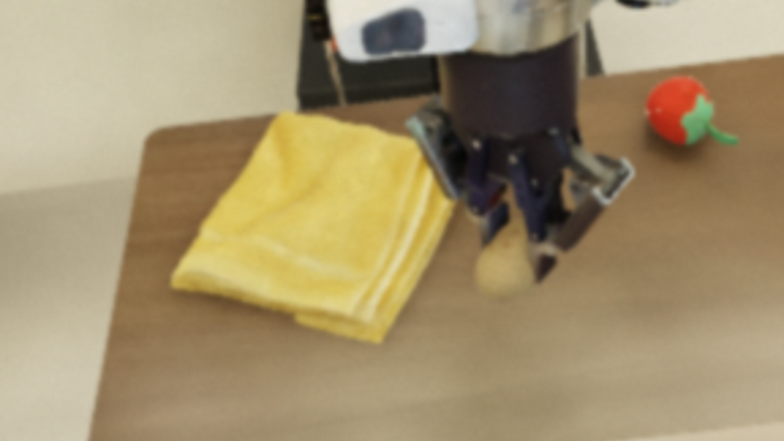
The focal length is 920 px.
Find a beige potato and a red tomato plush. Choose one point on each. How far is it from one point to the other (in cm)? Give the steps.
Beige potato: pixel (510, 259), depth ≈ 55.4 cm
Red tomato plush: pixel (671, 112), depth ≈ 72.5 cm
Offset across the image ≈ 16.5 cm
Depth offset = 72.5 − 55.4 = 17.1 cm
Distance = √(offset across the image² + depth offset²) = √(16.5² + 17.1²) = 23.8 cm
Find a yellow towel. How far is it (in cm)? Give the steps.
Location: (298, 240)
Edge pixels: (224, 193), (432, 252)
Size in pixels = √((432 − 224)² + (252 − 193)²) = 216 px
Physical size ≈ 17.4 cm
Depth = focal length × physical size ÷ size in pixels = 920 × 17.4 ÷ 216 = 74.1 cm
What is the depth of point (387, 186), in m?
0.718
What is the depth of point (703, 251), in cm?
67.9
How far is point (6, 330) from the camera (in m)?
1.532
